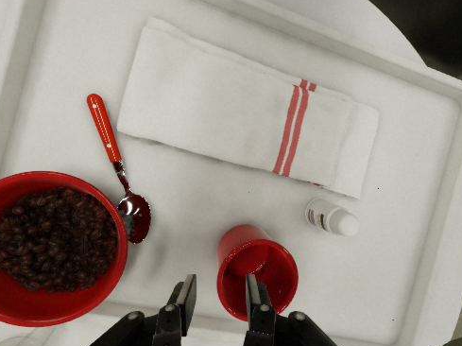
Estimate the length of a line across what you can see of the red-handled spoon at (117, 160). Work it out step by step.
Physical size ≈ 18.9 cm
Edges: (94, 93), (144, 239)
Apparent size = √((144 − 94)² + (239 − 93)²) = 154 px
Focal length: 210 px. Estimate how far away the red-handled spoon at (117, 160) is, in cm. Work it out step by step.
Distance from the camera = focal length × physical size ÷ apparent size = 210 × 18.9 ÷ 154 = 25.8 cm
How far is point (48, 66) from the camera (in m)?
0.260
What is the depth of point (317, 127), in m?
0.304
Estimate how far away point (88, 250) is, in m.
0.253
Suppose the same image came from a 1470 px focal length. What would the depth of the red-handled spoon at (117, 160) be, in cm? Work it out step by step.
Distance from the camera = focal length × physical size ÷ apparent size = 1470 × 18.9 ÷ 154 = 180.4 cm
